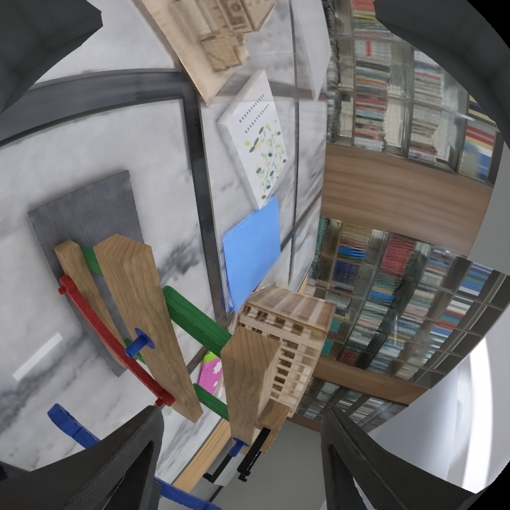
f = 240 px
Determine whether point column 63, row 91 is within 200 millimetres of the end-effector fingertips. No.
Q: lateral offset of the red brace @ column 66, row 280 from the end effector's fingertips. Reply in plain English. Measured left/right from the fingertips, the red brace @ column 66, row 280 sits 177 millimetres left.
I'm teleoperating. How do I nudge the gripper in its own frame to get to point column 88, row 111? Reply in plain English. The displacement from the fingertips to point column 88, row 111 in the end-effector frame is 166 millimetres left, 184 millimetres up and 157 millimetres forward.
Estimate the vertical offset, in the gripper's frame, from the end-effector axis to the red brace @ column 66, row 280. Reply in plain English. From the hand camera's perspective, the red brace @ column 66, row 280 is offset from the gripper centerline by 7 millimetres up.
After going 60 millimetres forward, am I still short of the red brace @ column 66, row 280? Yes.
How far does the hand have to reach forward to get level with point column 172, row 402? Reply in plain English. Along where the gripper points, the separation between its tips and point column 172, row 402 is 103 millimetres.
Find the left/right offset of point column 172, row 402 relative to the tips of the gripper. Reply in plain English. The horizontal offset in the image from the tool tip to point column 172, row 402 is 71 millimetres left.
